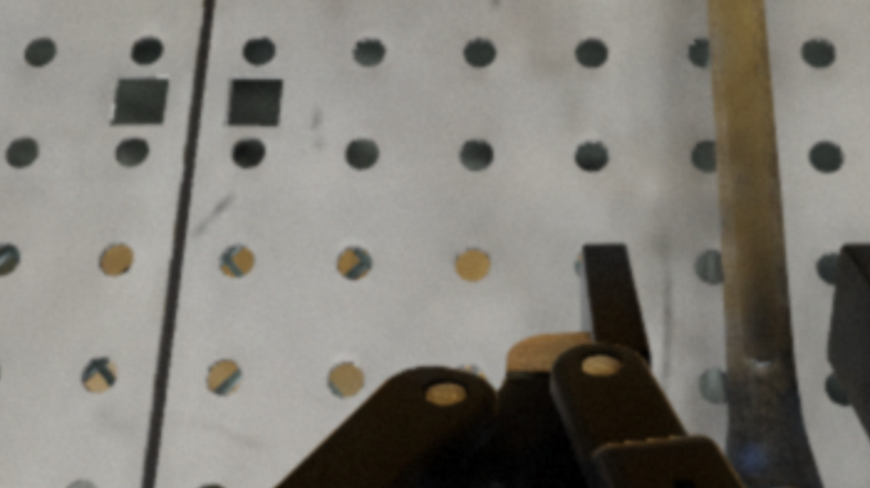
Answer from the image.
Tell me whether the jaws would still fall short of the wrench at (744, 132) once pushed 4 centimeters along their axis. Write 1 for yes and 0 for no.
0
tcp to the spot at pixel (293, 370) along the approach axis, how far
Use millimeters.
29 millimeters
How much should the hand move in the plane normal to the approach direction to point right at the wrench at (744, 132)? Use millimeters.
right 5 millimeters, then up 20 millimeters
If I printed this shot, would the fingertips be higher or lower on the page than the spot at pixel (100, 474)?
higher
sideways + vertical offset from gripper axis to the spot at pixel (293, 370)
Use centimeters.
left 8.1 centimeters, then down 3.3 centimeters
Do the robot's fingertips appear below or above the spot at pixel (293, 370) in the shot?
above
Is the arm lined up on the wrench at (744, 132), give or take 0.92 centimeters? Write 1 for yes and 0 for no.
0
